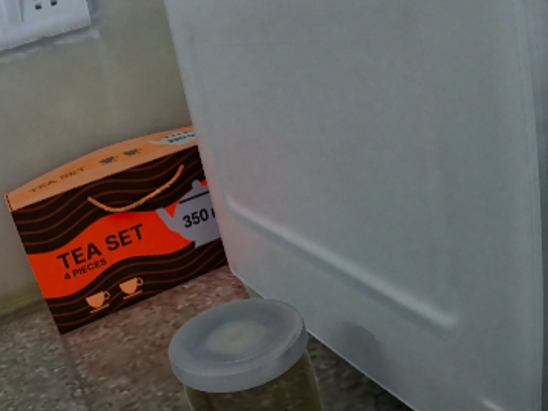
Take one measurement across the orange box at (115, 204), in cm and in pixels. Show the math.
Physical size ≈ 16.7 cm
Edge pixels: (93, 151), (153, 295)
Size in pixels = sqrt((153 - 93)^2 + (295 - 151)^2) = 156 px
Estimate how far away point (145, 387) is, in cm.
46.1
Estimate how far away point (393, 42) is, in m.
0.24
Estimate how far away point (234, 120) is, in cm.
41.7
